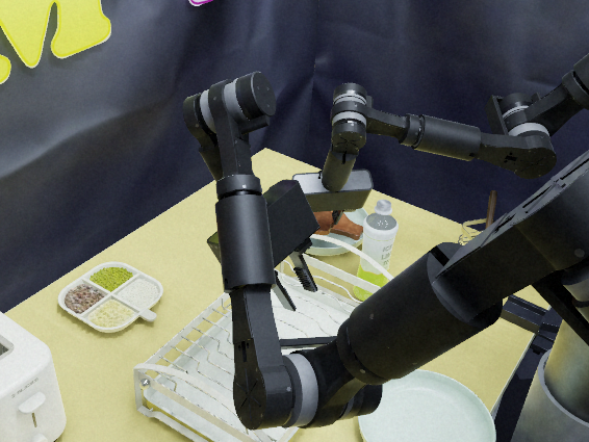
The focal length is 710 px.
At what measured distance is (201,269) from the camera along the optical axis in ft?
4.512

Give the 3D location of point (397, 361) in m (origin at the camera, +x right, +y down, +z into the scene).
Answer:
(0.094, 0.128, 0.656)

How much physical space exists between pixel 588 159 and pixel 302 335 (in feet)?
2.594

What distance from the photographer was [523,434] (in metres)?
1.124

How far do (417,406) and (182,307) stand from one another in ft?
1.465

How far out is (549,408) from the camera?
1047mm

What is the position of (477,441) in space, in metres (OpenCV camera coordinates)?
(0.273, 0.330, 1.080)

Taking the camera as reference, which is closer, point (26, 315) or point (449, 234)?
point (26, 315)

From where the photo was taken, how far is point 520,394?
7.054 ft

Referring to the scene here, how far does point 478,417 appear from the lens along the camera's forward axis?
1108mm

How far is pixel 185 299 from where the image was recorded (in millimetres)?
1305

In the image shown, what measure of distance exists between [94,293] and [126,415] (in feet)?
0.900

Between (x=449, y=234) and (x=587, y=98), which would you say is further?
(x=449, y=234)

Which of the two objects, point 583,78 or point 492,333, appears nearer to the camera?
point 583,78

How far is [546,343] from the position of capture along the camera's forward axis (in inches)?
50.00

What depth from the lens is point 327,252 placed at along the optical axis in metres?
1.410

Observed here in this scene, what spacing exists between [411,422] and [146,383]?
407 millimetres
